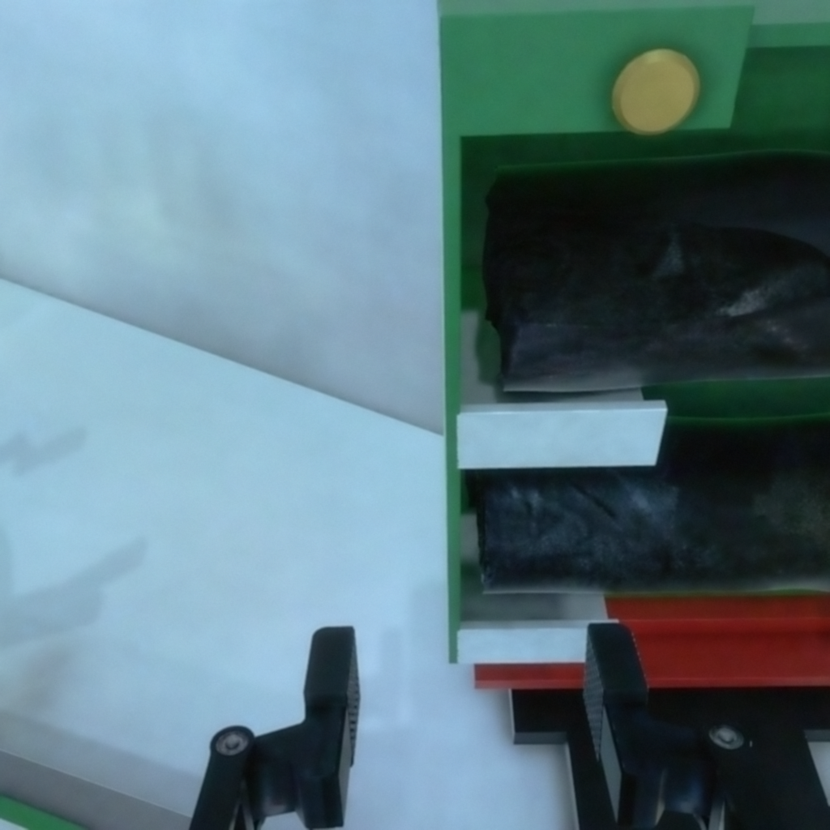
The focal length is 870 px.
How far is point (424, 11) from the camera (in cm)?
33.3
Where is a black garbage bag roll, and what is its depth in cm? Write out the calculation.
Location: (680, 246)
Edge pixels: (652, 158), (665, 383)
Apparent span = √((665 - 652)² + (383 - 158)²) = 225 px
Physical span ≈ 4.6 cm
Distance from the camera = focal length × physical span / apparent span = 870 × 4.6 / 225 = 17.8 cm
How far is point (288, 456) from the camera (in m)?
0.465
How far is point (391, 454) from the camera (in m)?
0.463
